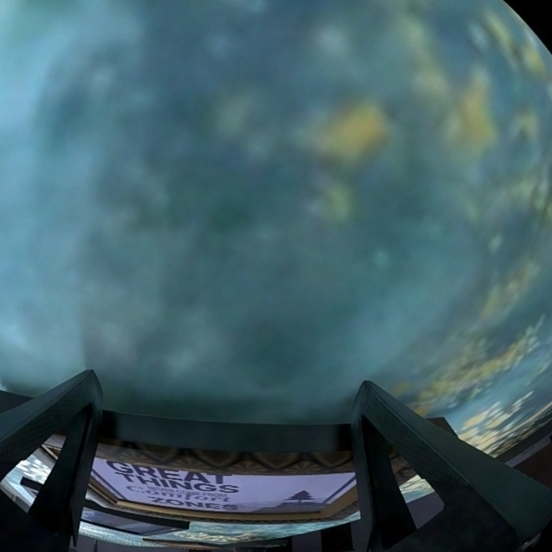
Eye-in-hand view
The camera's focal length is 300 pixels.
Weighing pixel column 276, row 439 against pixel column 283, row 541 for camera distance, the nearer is pixel column 276, row 439.
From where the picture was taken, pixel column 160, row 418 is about 92 mm away.
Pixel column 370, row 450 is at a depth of 84 mm.
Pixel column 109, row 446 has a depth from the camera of 80 mm.
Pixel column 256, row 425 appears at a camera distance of 97 mm.
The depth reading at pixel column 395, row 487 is 75 mm.
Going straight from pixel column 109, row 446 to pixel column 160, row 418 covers 23 mm.
